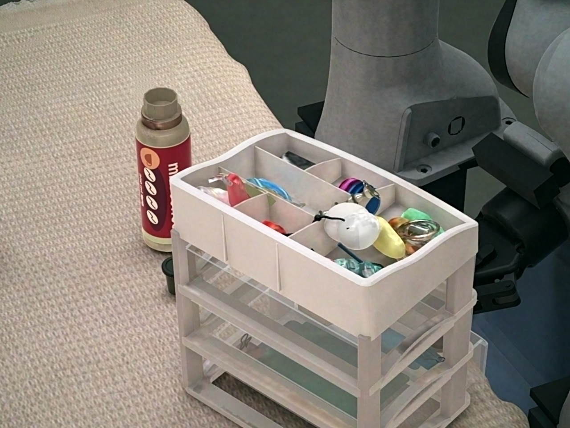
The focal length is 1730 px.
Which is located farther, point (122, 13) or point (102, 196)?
point (122, 13)

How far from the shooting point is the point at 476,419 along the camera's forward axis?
5.050ft

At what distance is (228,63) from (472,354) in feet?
2.064

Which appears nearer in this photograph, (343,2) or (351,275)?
(351,275)

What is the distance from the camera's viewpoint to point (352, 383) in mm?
1383

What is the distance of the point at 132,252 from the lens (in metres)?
1.727

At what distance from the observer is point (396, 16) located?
1.726 meters

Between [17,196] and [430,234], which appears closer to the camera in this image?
[430,234]

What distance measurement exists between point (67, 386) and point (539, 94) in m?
0.521

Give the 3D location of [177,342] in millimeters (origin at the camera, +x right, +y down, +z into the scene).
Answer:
(-101, 120, 1620)

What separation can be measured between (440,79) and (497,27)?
0.184 m

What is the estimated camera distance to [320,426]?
1441 mm

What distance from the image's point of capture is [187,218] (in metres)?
1.425

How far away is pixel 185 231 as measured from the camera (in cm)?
143.9

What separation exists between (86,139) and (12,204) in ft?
0.443

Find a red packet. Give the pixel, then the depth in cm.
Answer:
(233, 187), 141.5 cm

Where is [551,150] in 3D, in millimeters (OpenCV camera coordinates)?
(241, -57, 1556)

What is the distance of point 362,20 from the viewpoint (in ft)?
5.696
